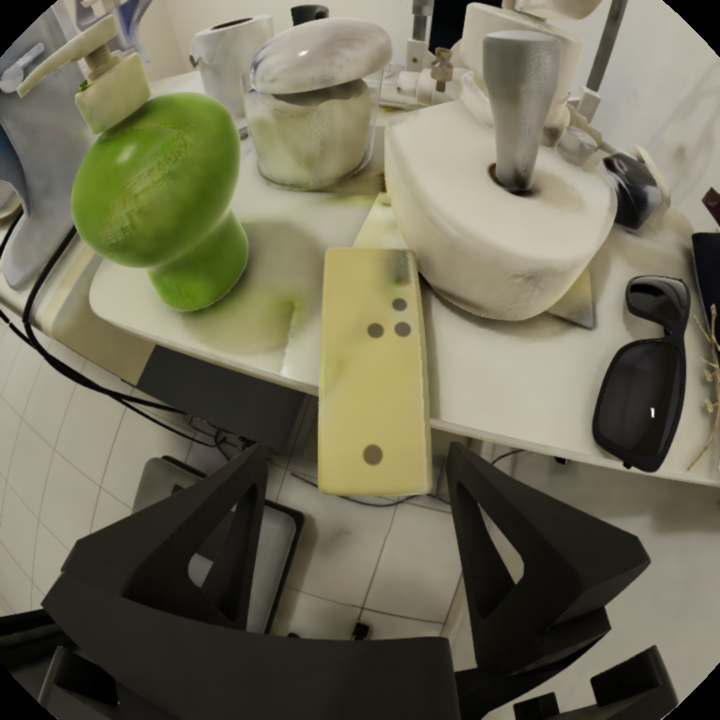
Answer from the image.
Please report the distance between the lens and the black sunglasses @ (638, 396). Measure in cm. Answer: 11.4
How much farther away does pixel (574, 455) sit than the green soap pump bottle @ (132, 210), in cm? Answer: 5.4
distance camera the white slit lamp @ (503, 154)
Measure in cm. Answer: 11.6
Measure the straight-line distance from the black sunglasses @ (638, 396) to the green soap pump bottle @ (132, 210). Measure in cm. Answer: 22.3
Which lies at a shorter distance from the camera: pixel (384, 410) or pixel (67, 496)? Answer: pixel (384, 410)
